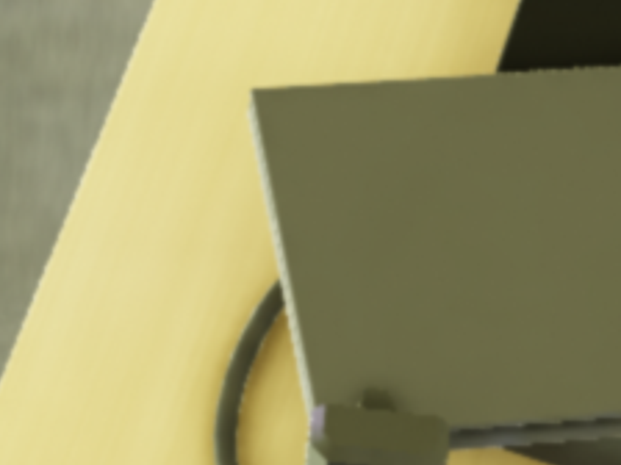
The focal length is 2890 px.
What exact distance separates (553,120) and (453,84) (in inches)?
2.21

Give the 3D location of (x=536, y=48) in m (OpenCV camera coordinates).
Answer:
(0.123, -0.100, 1.571)

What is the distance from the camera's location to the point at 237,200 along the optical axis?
1621 millimetres

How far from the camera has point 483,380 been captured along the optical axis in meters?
1.390

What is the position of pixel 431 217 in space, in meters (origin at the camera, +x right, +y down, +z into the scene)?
(0.061, -0.008, 1.456)

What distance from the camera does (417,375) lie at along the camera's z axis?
54.68 inches

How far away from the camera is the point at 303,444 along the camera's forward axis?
1.567m

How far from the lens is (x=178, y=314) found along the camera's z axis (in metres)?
1.591

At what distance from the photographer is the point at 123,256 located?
160.3 centimetres

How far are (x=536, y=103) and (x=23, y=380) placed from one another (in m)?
0.317

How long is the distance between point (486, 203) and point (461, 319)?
0.079 meters

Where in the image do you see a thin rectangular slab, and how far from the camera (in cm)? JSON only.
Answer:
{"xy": [447, 189], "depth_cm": 146.9}

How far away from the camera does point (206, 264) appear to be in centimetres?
160.4

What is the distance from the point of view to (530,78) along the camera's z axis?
152.6 cm
